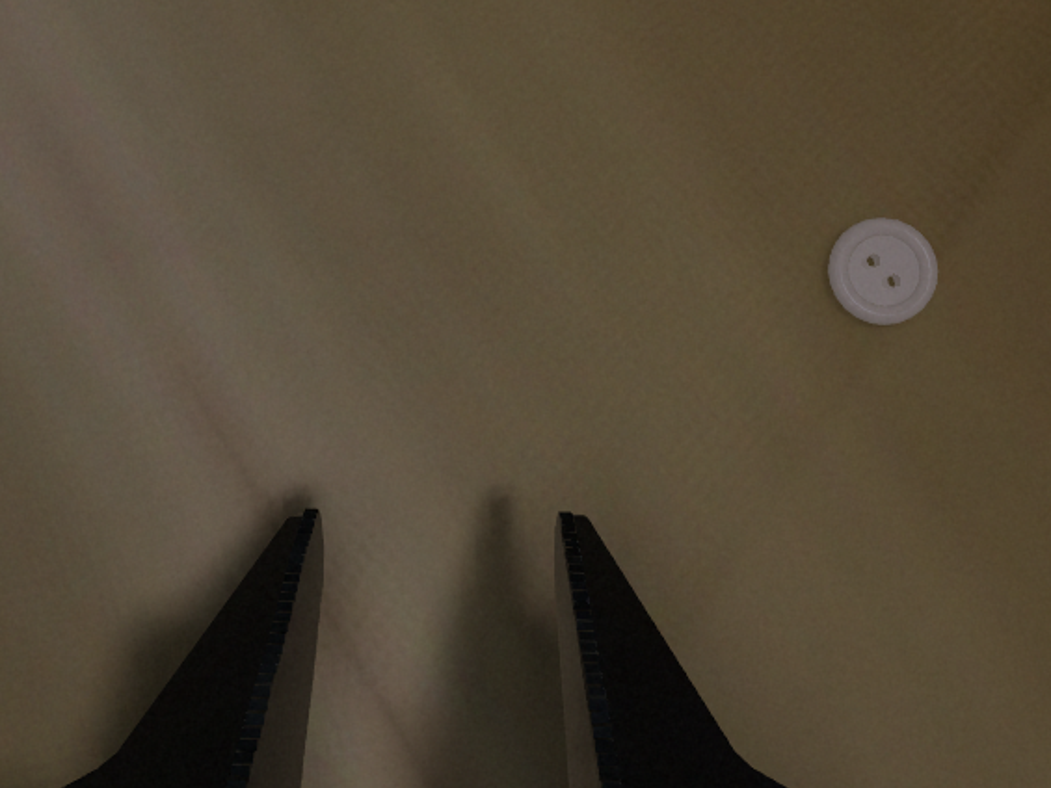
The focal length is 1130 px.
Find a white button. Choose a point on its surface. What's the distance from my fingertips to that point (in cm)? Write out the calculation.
Where the fingertips would meet: at (439, 526), depth ≈ 9.2 cm
White button: at (914, 274), depth ≈ 12.1 cm
Ahead = object depth − fingertip depth = 12.1 − 9.2 = 2.9 cm
Right of the fingertips ≈ 5.0 cm
Down from the fingertips ≈ -2.1 cm
Distance = √(ahead² + right² + down²) = √(2.9² + 5.0² + (-2.1)²) = 6.1 cm
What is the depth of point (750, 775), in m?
0.061
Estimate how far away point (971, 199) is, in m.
0.124
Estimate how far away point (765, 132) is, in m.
0.125
